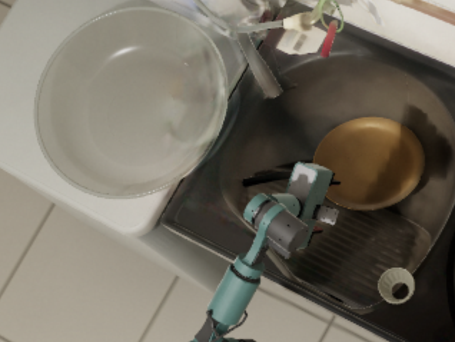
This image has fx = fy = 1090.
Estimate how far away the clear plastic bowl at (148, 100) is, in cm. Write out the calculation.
Real size: about 41.7 cm
Edges: (34, 102), (227, 102)
Size in pixels = 227 - 34 = 193 px
Depth = focal length * real size / size in pixels = 1090 * 41.7 / 193 = 235.5 cm
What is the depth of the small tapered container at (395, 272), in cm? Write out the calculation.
Real size: about 7.0 cm
Edges: (396, 267), (396, 303)
Size in pixels = 303 - 267 = 36 px
Depth = focal length * real size / size in pixels = 1090 * 7.0 / 36 = 211.9 cm
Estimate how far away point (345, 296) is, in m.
2.12
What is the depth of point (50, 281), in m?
3.19
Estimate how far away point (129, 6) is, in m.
2.37
